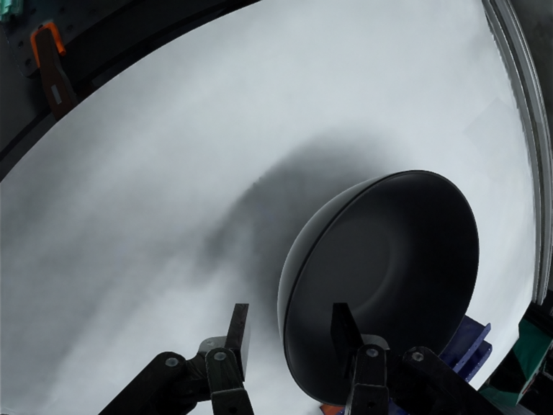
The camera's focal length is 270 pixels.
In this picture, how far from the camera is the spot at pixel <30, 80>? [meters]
The camera is 0.167 meters from the spot at pixel <30, 80>.
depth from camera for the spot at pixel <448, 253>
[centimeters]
About 19.9 centimeters from the camera.
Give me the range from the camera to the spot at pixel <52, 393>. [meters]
Roughly 0.104 meters.
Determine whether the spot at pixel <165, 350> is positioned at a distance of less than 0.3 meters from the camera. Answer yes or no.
Yes
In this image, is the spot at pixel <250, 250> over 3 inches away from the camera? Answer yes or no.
Yes
